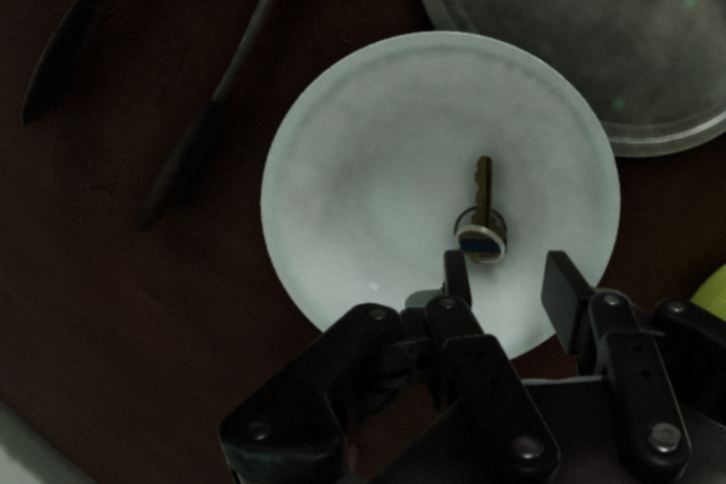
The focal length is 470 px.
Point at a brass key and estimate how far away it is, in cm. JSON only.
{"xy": [483, 224], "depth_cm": 20.1}
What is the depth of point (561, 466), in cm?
7.1
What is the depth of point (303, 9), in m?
0.179
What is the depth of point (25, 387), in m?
0.255
